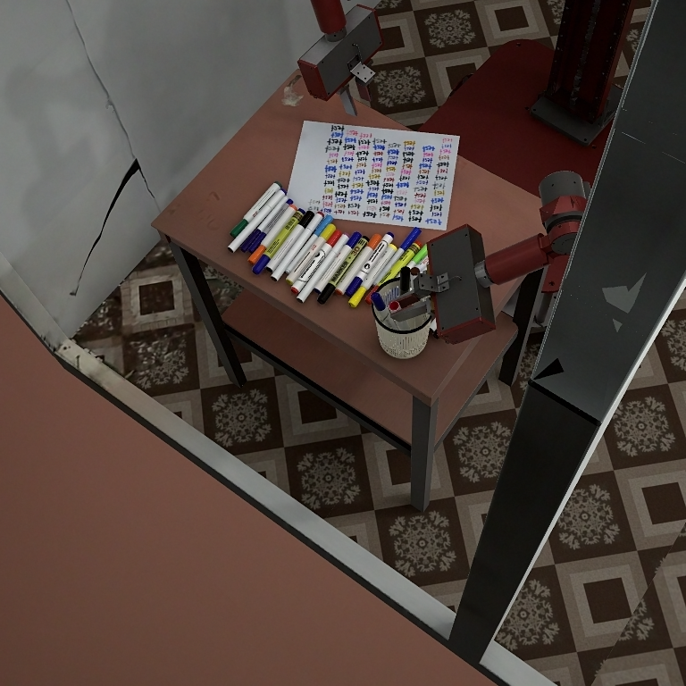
- the point at [623, 576] distance from lens (feet): 6.8
- the black-capped yellow-green marker at [354, 256] depth (feet): 5.1
- the white test paper sheet at [347, 156] depth (from camera) (feet): 5.5
